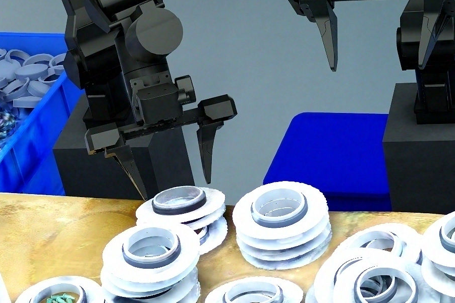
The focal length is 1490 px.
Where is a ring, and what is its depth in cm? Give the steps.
Location: (284, 295)
Edge pixels: (214, 289), (301, 289)
Size in pixels = 301 - 214 = 87 px
Physical size ≈ 10.2 cm
Depth = focal length * physical size / size in pixels = 1490 * 10.2 / 87 = 174.7 cm
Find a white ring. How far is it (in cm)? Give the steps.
Location: (201, 204)
Edge pixels: (135, 211), (224, 197)
Size in pixels = sqrt((224 - 135)^2 + (211 - 197)^2) = 90 px
Physical size ≈ 11.2 cm
Depth = focal length * physical size / size in pixels = 1490 * 11.2 / 90 = 185.4 cm
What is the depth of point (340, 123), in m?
2.385
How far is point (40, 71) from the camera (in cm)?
298.0
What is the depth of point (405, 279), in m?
1.576
